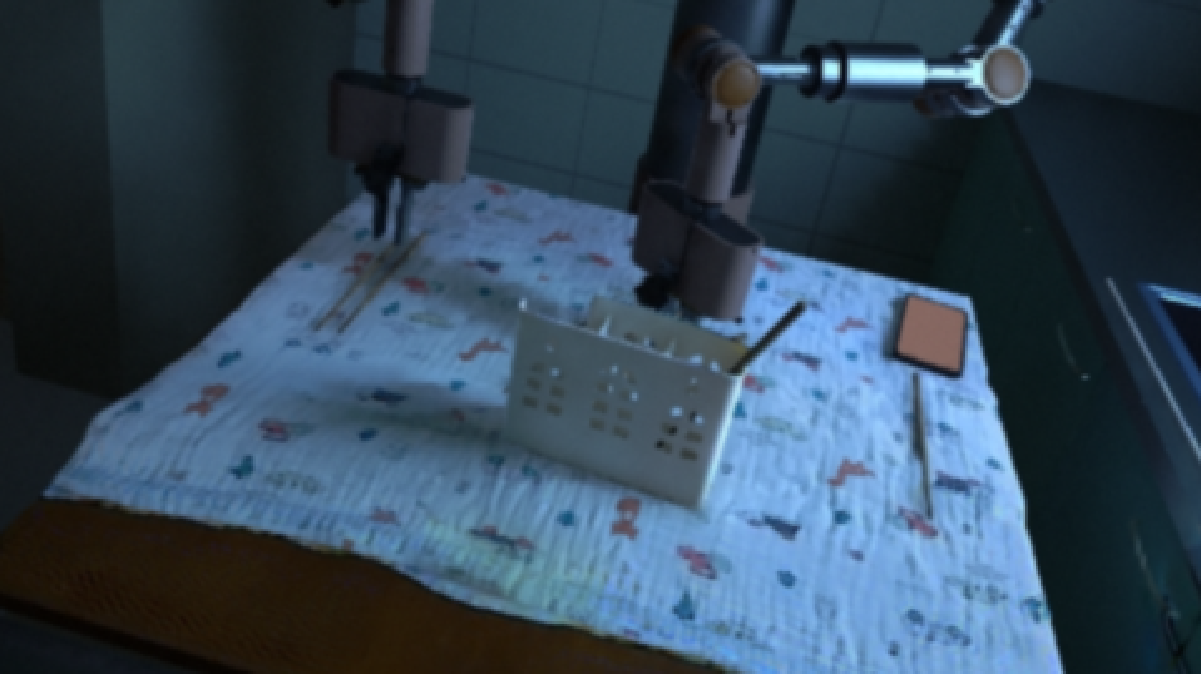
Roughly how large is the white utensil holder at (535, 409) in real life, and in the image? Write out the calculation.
True size ≈ 19.1 cm
Edges: (511, 355), (726, 427)
Size in the image = √((726 − 511)² + (427 − 355)²) = 227 px
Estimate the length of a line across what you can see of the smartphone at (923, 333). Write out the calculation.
True size ≈ 7.9 cm
Edges: (898, 325), (965, 346)
Size in the image = √((965 − 898)² + (346 − 325)²) = 70 px
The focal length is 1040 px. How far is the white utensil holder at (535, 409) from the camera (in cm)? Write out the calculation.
Distance = focal length × true size ÷ size in the image = 1040 × 19.1 ÷ 227 = 87.5 cm
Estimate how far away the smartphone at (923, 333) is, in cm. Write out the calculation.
Distance = focal length × true size ÷ size in the image = 1040 × 7.9 ÷ 70 = 117.4 cm
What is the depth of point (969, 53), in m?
1.09
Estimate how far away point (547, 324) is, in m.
0.86
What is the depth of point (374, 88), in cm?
102.3
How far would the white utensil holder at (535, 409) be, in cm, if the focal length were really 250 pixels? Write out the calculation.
Distance = focal length × true size ÷ size in the image = 250 × 19.1 ÷ 227 = 21.0 cm
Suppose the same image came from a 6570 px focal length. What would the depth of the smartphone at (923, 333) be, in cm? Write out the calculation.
Distance = focal length × true size ÷ size in the image = 6570 × 7.9 ÷ 70 = 741.5 cm
